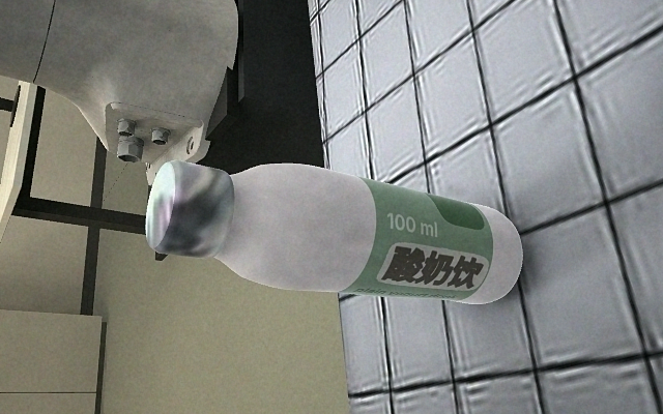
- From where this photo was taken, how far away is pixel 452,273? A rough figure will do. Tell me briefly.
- 7 in or so.
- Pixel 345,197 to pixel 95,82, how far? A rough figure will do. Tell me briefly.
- Roughly 15 in in a straight line.
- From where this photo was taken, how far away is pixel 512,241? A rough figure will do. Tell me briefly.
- Its depth is about 8 in.
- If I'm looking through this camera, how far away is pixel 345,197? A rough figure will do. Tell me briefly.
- Estimated at 6 in.
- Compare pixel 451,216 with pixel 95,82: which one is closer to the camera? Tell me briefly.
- That's pixel 451,216.
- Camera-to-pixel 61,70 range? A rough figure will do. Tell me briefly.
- Estimated at 18 in.
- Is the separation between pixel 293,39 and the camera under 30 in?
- Yep
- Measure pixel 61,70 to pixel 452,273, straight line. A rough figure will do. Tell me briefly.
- About 15 in, straight-line.
